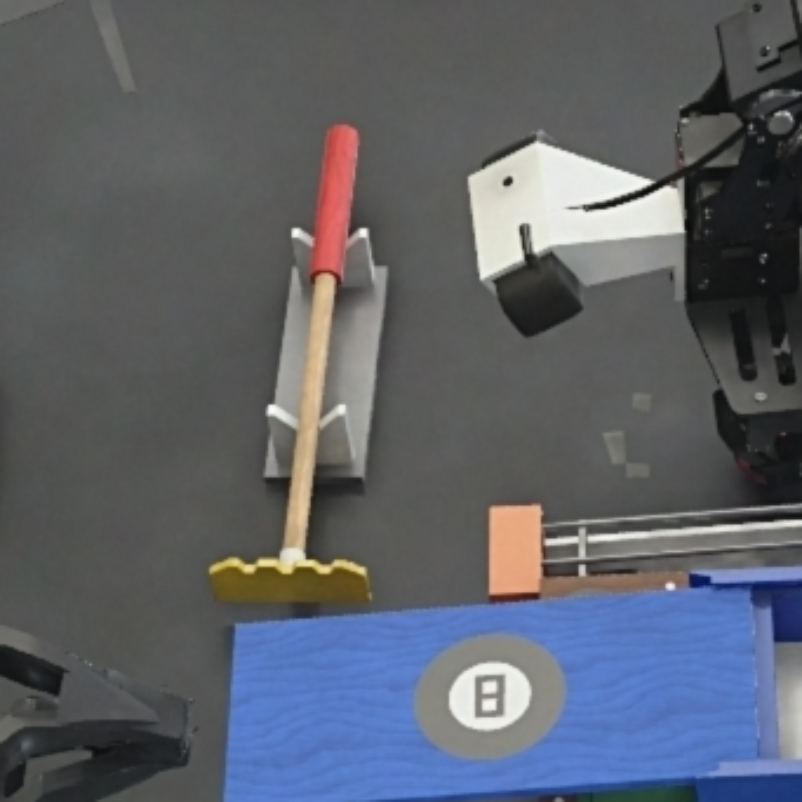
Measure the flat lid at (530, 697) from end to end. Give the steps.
True size ≈ 19.3 cm
Endpoints: (228, 720), (754, 681)
Size in pixels = √((754 − 228)² + (720 − 681)²) = 527 px
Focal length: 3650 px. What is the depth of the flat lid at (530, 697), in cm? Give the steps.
Depth = focal length × true size ÷ size in pixels = 3650 × 19.3 ÷ 527 = 133.7 cm
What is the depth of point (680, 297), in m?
1.481
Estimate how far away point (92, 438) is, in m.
1.632
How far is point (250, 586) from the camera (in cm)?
153.8
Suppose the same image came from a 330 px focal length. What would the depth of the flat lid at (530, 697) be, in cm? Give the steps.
Depth = focal length × true size ÷ size in pixels = 330 × 19.3 ÷ 527 = 12.1 cm
